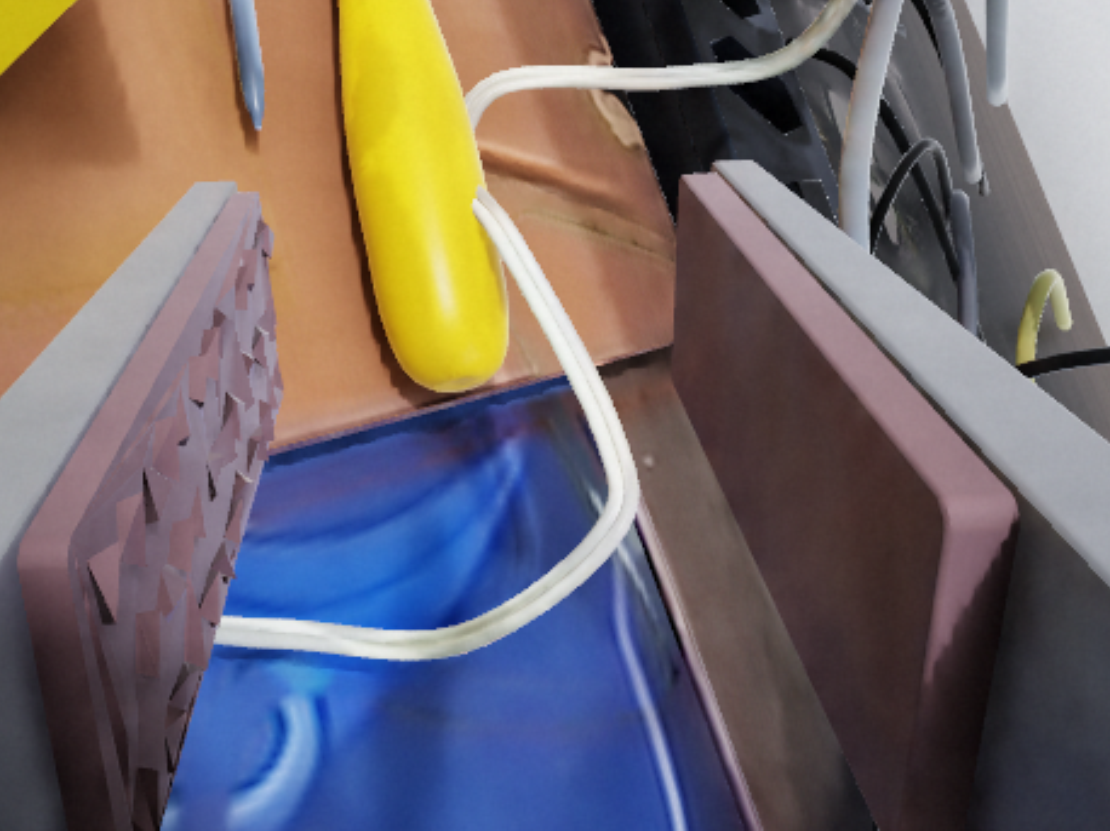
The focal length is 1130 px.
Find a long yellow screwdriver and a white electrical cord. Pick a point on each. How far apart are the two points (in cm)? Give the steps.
Long yellow screwdriver: at (396, 185), depth ≈ 18.4 cm
White electrical cord: at (386, 645), depth ≈ 17.1 cm
Gap in the image plane ≈ 7.1 cm
Depth gap = 18.4 - 17.1 = 1.3 cm
Distance = √(gap in the image plane² + depth gap²) = √(7.1² + 1.3²) = 7.2 cm
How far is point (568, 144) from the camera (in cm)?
25.1
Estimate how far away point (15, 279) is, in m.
0.154
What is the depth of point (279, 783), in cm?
17.1
